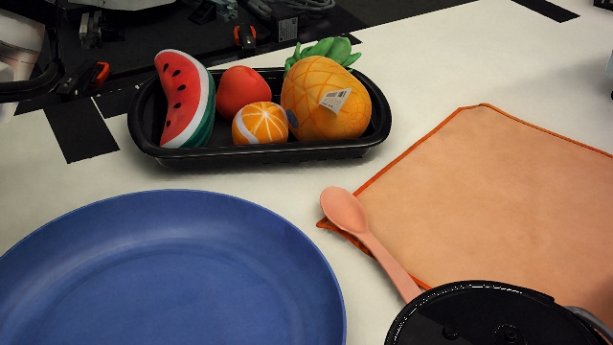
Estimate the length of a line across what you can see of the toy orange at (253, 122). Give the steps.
Actual size ≈ 5.2 cm
Opposite edges: (231, 124), (287, 121)
Size in the image = sqrt((287 - 231)^2 + (124 - 121)^2) = 56 px
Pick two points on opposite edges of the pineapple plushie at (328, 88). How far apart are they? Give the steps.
Actual size ≈ 7.9 cm
Opposite edges: (281, 91), (363, 86)
Size in the image = sqrt((363 - 281)^2 + (91 - 86)^2) = 82 px
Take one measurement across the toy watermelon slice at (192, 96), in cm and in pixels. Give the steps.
Actual size ≈ 4.5 cm
Opposite edges: (167, 99), (215, 95)
Size in the image = sqrt((215 - 167)^2 + (99 - 95)^2) = 48 px
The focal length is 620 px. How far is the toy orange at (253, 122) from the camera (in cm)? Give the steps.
Depth = focal length * actual size / size in the image = 620 * 5.2 / 56 = 57.6 cm
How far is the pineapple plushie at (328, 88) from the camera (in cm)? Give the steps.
Depth = focal length * actual size / size in the image = 620 * 7.9 / 82 = 59.7 cm
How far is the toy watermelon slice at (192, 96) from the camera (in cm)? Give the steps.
Depth = focal length * actual size / size in the image = 620 * 4.5 / 48 = 58.1 cm
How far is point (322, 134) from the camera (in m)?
0.573
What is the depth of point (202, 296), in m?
0.457
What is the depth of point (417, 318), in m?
0.349
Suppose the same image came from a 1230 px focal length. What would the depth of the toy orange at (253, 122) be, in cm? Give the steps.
Depth = focal length * actual size / size in the image = 1230 * 5.2 / 56 = 114.2 cm
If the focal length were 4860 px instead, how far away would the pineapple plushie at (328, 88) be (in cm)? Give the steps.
Depth = focal length * actual size / size in the image = 4860 * 7.9 / 82 = 468.2 cm
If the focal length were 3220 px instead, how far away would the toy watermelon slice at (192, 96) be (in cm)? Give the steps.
Depth = focal length * actual size / size in the image = 3220 * 4.5 / 48 = 301.9 cm
